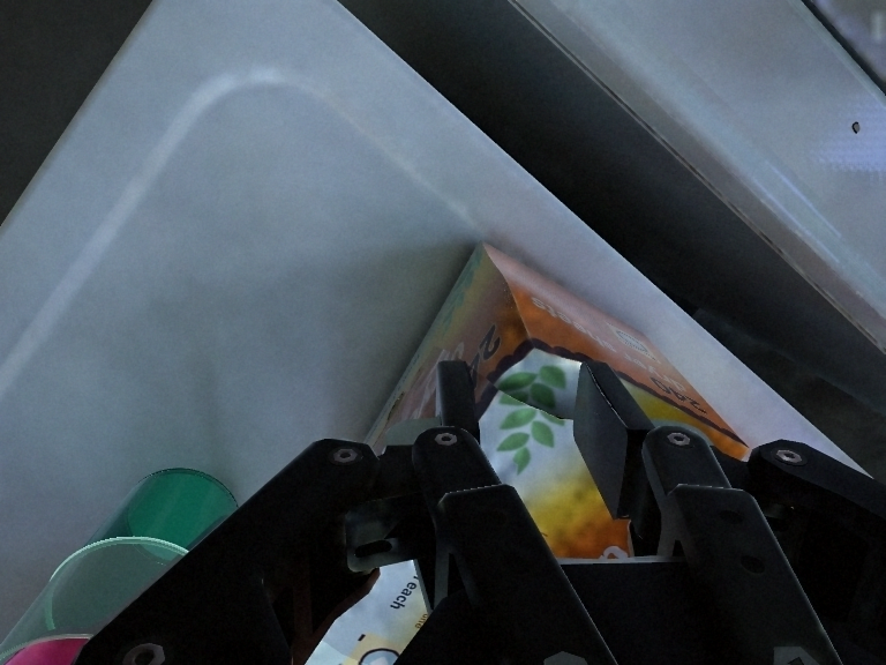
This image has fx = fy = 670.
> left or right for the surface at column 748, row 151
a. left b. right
b
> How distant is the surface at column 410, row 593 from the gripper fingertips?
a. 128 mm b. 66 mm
a
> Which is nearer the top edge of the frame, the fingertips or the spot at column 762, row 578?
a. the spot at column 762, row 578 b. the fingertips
b
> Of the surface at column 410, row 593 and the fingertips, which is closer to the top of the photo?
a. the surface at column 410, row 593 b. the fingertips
b
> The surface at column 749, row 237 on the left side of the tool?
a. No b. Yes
a
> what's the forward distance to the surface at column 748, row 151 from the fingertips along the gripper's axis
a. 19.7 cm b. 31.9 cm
a
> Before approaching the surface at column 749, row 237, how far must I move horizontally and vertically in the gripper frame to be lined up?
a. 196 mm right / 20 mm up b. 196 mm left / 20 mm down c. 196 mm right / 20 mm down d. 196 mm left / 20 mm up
c
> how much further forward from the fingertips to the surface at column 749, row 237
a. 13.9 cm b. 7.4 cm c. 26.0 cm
c
